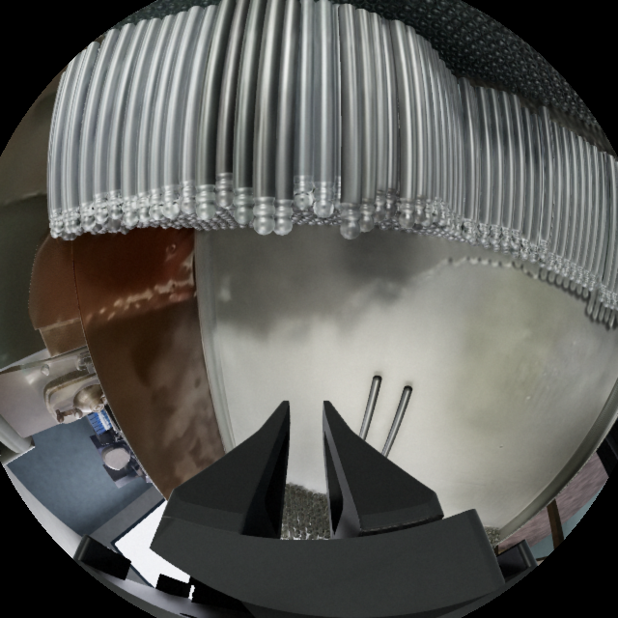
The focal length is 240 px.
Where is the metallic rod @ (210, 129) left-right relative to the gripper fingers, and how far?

4.1 cm to the left

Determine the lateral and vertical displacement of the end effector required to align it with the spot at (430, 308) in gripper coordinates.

11.3 cm to the right and 1.8 cm up

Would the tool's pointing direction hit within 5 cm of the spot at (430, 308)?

no

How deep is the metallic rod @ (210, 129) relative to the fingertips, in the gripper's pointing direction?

about 1.0 cm

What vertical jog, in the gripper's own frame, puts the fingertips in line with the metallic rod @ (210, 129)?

13.2 cm up

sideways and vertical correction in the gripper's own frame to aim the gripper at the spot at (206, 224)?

9.6 cm to the left and 9.3 cm up

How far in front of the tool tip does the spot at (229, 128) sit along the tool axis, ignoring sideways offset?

about 1.4 cm

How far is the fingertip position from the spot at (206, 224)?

about 18.6 cm

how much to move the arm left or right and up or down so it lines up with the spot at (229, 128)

3.4 cm to the left and 13.3 cm up

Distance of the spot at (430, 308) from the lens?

about 19.8 cm

